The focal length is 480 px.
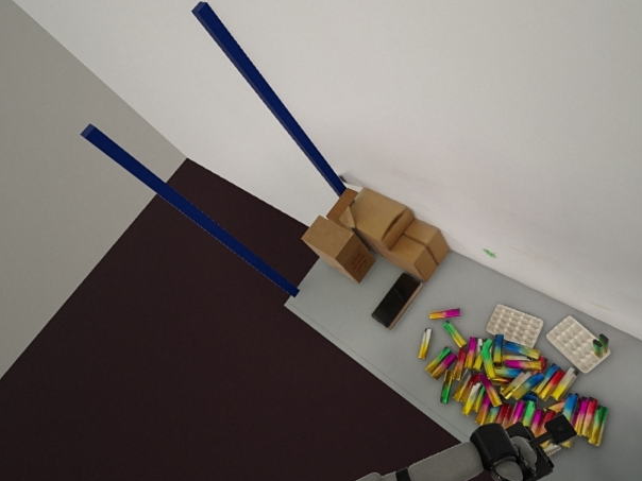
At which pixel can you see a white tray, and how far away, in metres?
(522,322), 1.155 metres

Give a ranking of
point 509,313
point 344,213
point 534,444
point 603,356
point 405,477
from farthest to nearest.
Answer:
point 344,213, point 509,313, point 603,356, point 534,444, point 405,477

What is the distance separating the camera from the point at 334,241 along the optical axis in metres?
1.345

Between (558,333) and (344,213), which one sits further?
(344,213)

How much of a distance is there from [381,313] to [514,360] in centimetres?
38.0

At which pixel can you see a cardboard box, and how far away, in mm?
(382, 212), 1303 mm

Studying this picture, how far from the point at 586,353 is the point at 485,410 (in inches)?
10.32

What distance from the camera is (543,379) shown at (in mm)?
1052

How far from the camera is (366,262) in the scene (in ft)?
4.663

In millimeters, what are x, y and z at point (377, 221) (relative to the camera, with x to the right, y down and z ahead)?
(158, -51, 1296)

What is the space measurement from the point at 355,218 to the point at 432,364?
0.442 m

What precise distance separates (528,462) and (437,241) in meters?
0.610

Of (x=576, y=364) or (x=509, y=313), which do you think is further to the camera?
(x=509, y=313)

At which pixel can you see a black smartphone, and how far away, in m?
(391, 309), 1.334 m

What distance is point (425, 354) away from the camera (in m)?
1.228

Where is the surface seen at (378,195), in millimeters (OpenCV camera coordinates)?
(166, -125, 1339)

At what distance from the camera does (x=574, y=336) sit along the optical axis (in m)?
1.079

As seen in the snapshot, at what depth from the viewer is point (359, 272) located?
1.418 meters

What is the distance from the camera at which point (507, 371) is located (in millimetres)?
1103

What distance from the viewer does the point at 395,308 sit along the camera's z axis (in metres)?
1.330
